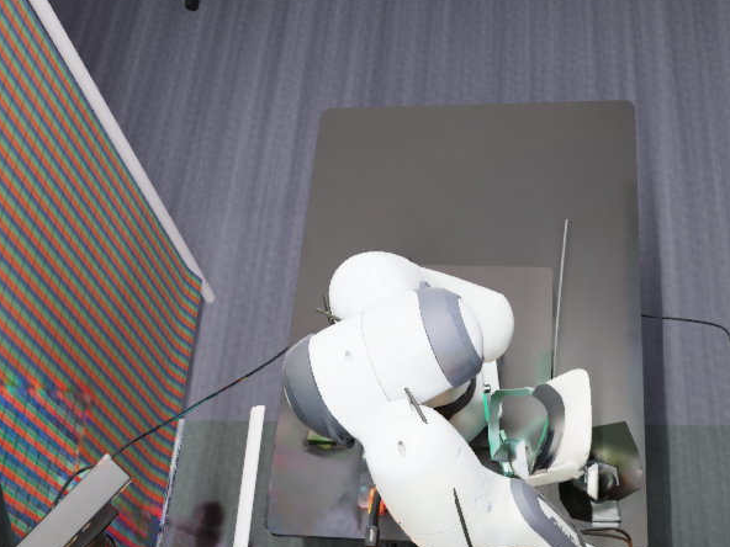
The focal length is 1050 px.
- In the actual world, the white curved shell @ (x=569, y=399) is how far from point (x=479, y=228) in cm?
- approx. 52 centimetres
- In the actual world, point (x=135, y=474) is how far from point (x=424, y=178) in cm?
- approx. 99 centimetres
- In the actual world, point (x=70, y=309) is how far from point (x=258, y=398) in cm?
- approx. 78 centimetres
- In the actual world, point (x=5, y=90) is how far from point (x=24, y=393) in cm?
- approx. 55 centimetres
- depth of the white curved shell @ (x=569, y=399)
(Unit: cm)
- approx. 152 centimetres
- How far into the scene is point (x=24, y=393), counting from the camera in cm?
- approx. 194 centimetres
